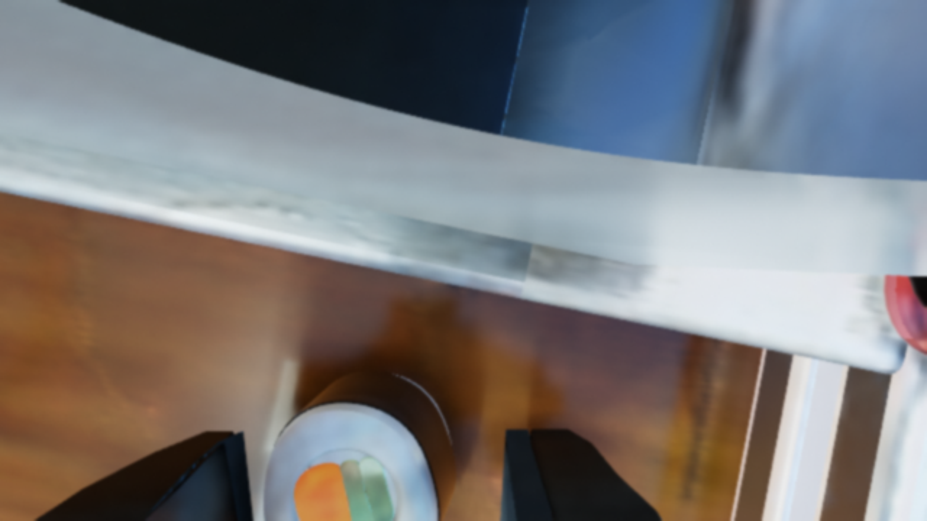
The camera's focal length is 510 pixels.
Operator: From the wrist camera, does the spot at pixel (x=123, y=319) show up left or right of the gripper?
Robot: Confirmed: left.
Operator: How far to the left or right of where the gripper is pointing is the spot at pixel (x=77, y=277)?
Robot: 7.1 centimeters left, roughly.
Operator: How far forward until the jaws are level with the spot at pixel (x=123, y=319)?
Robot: I'd say 2.3 centimeters.
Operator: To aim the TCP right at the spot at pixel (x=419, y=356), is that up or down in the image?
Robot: Looks like up.
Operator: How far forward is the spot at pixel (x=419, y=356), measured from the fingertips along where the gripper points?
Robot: Roughly 2.2 centimeters.
